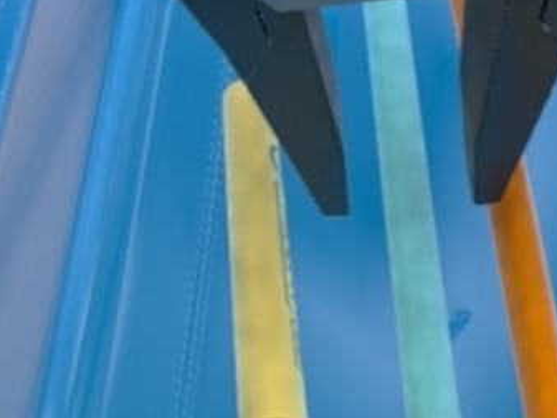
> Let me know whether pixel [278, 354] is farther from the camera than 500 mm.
No
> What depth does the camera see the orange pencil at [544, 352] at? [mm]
246
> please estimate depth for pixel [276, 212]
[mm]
276
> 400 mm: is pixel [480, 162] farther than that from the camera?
No
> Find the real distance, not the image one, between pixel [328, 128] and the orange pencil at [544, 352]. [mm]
44
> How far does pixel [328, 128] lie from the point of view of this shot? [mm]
244
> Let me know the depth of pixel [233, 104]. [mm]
295
